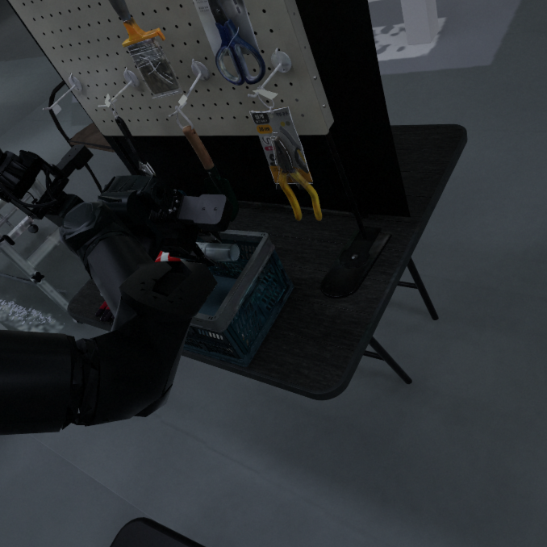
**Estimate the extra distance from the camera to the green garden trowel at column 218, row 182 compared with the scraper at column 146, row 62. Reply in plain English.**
Looks like 174 millimetres.

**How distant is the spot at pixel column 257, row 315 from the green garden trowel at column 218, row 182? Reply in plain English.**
It's about 256 millimetres.

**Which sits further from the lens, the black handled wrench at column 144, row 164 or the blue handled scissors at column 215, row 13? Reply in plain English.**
Farther: the black handled wrench

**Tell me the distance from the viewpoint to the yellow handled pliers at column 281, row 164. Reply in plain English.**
Maybe 823 millimetres.

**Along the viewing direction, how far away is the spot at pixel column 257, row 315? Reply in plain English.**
The spot at pixel column 257, row 315 sits about 940 millimetres away.

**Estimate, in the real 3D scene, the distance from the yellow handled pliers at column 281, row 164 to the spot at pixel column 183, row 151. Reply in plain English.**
The distance is about 457 millimetres.

